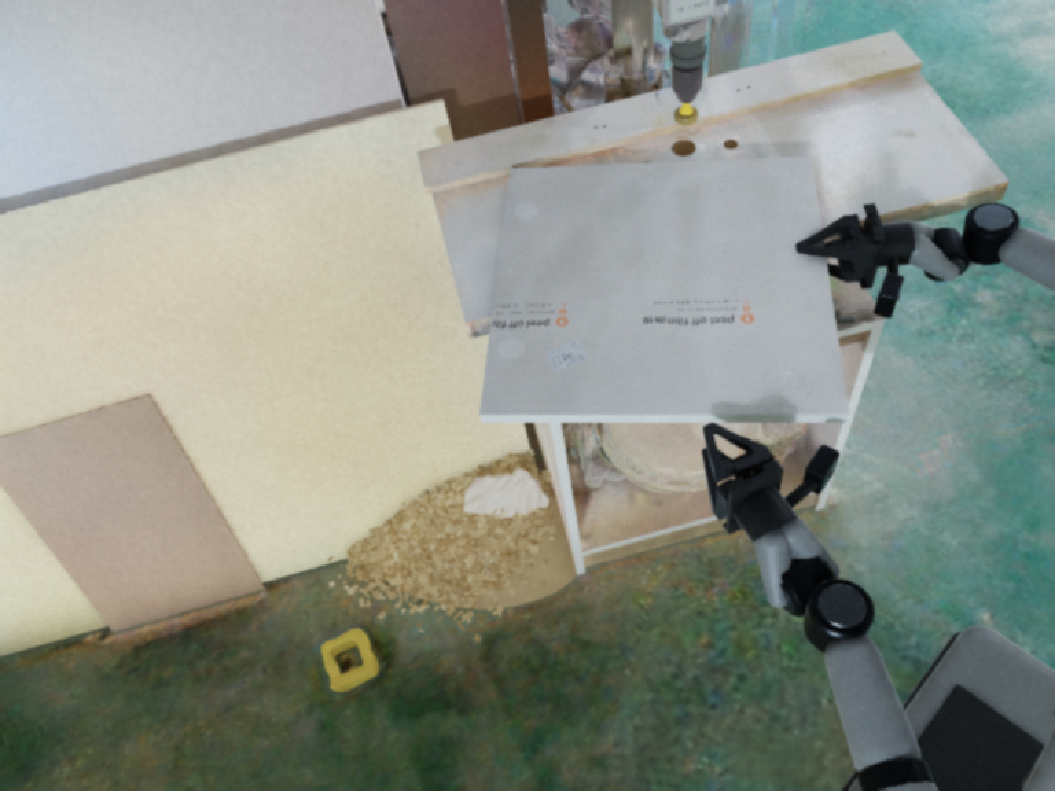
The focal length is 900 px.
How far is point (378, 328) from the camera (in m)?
1.689
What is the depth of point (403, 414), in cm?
180.5
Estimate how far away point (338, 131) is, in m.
1.476
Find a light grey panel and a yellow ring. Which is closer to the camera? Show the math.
Light grey panel: pixel (647, 316), depth ≈ 117.6 cm
Yellow ring: pixel (339, 681), depth ≈ 180.0 cm
Depths: 117.6 < 180.0
Closer: light grey panel
